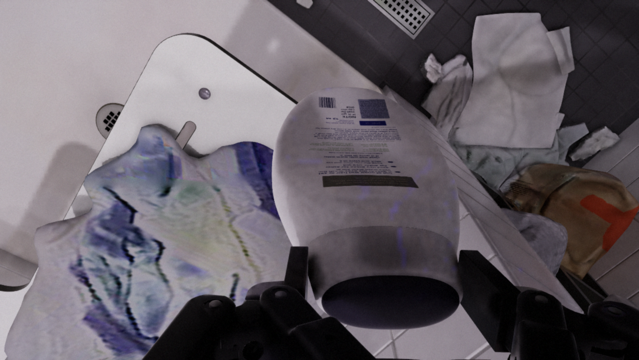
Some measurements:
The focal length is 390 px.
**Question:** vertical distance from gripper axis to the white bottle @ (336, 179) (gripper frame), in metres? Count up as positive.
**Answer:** +0.029

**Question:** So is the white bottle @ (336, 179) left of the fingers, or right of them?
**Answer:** left

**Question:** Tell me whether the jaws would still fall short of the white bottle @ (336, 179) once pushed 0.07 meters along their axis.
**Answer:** no

